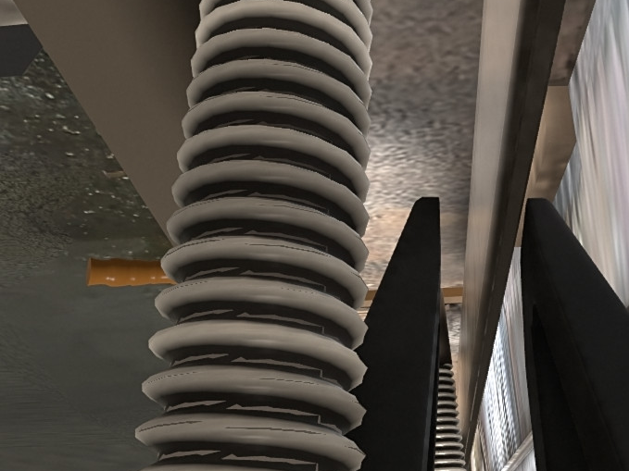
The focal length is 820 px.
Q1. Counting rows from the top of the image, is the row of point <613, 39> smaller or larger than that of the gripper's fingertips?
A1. smaller

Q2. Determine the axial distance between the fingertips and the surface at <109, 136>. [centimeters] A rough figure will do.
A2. approximately 3 cm

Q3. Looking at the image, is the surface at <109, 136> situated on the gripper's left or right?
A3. left

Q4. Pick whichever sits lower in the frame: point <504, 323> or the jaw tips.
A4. point <504, 323>

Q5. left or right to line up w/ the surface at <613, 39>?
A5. right

